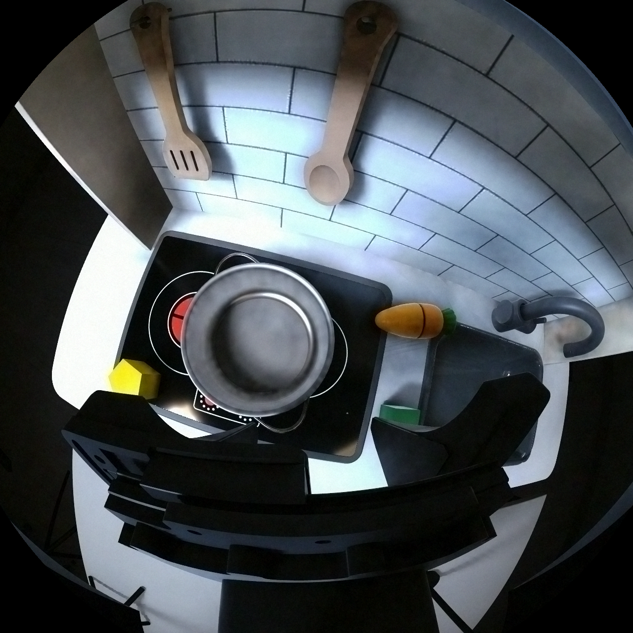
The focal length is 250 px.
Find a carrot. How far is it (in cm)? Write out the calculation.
Position in the image: (411, 313)
Edge pixels: (399, 305), (399, 336)
Size in the image = 336 − 305 = 31 px
Physical size ≈ 3.1 cm
Depth = focal length × physical size / size in the image = 250 × 3.1 / 31 = 25.0 cm
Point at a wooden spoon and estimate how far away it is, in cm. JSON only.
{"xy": [330, 162], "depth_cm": 14.3}
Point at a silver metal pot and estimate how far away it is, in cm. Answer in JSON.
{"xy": [245, 360], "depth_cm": 23.3}
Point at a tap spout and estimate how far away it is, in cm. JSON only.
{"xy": [528, 311], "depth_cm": 23.0}
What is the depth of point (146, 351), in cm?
22.0
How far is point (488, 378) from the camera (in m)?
0.332
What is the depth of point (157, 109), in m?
0.122
